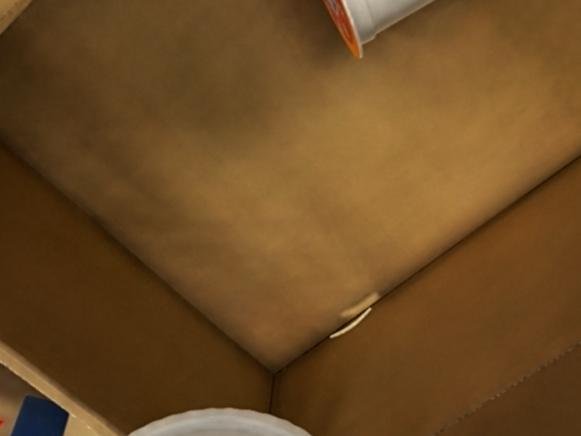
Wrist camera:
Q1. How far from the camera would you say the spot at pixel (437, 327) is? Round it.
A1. 0.27 m.

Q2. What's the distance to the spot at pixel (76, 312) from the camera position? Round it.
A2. 0.26 m.

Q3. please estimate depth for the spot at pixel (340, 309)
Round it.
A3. 0.31 m.

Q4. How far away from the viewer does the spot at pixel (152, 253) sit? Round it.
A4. 0.30 m.

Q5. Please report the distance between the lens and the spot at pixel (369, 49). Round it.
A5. 0.26 m.

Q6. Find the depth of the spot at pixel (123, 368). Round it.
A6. 0.26 m.

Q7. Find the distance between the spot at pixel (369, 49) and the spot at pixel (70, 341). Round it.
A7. 0.11 m.

